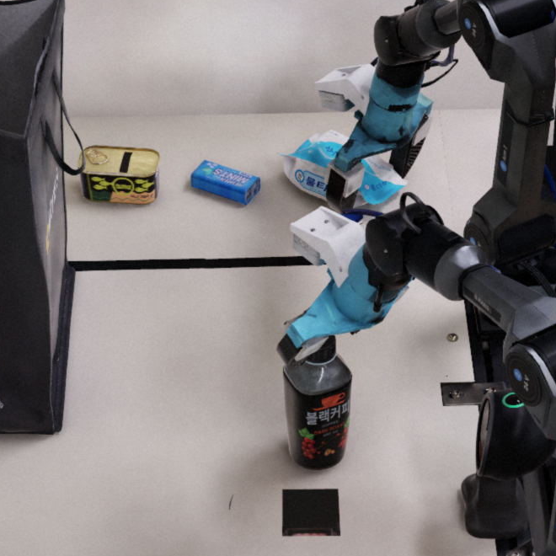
**Depth reading at the coffee bottle at pixel [308, 437]? (in meters) Tell me briefly.**
Roughly 2.68 m.

**In this picture, how far from the camera is the rectangular tin at pixel [107, 179]? (in meters) Answer in a sentence.**
The rectangular tin at pixel [107, 179] sits about 3.07 m away.

**Let me know whether the black rounded gadget at pixel [503, 516] is farther from the camera than 1 m. Answer yes or no.**
Yes

**Range to the surface at [169, 186]? (in meters) Tell me briefly.**
3.12 m.

**need distance the black rounded gadget at pixel [503, 516] to the coffee bottle at pixel [308, 437]
(in meters) Answer in a sentence.**
They're about 0.22 m apart.

**Less than 1 m from the camera: is that where the surface at [501, 451] is? Answer yes or no.**
No

**What depth does the camera see the surface at [179, 214] at? (in meters) Tell me briefly.**
Roughly 3.08 m from the viewpoint.

**Camera-to-surface at [168, 136] range? (in meters) Tell me briefly.**
About 3.20 m.

